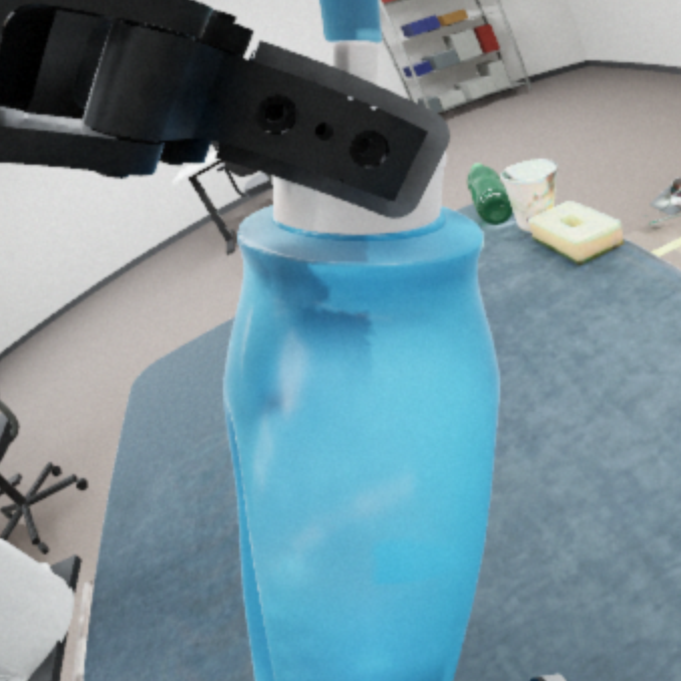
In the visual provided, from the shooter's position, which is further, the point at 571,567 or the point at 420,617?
the point at 571,567

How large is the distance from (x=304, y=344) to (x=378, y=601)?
0.153 feet

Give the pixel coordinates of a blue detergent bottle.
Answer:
[370,555]

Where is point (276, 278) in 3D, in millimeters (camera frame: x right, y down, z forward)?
(-12, -12, 97)

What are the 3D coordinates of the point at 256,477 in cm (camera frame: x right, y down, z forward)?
(-1.5, 2.3, 8.7)

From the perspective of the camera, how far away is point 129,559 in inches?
19.20

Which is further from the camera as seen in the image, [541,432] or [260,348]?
[541,432]

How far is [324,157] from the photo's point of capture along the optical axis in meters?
0.08

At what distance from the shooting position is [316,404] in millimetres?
88

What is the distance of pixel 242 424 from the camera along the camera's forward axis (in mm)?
93

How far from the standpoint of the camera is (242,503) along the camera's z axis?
0.13 m

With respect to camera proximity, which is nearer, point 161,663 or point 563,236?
point 161,663

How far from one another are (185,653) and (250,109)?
0.42m

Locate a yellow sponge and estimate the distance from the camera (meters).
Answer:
[565,234], 0.606 meters

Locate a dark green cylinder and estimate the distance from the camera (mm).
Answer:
(485,191), 742 mm

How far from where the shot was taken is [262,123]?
8.0 cm

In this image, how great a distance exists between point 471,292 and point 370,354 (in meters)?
0.03

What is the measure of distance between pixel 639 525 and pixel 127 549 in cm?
49.6

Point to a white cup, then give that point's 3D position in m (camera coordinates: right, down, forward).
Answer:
[529, 185], at (0.250, -0.214, 0.655)

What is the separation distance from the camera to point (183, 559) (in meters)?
0.46

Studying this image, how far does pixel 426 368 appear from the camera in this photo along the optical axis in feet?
0.30
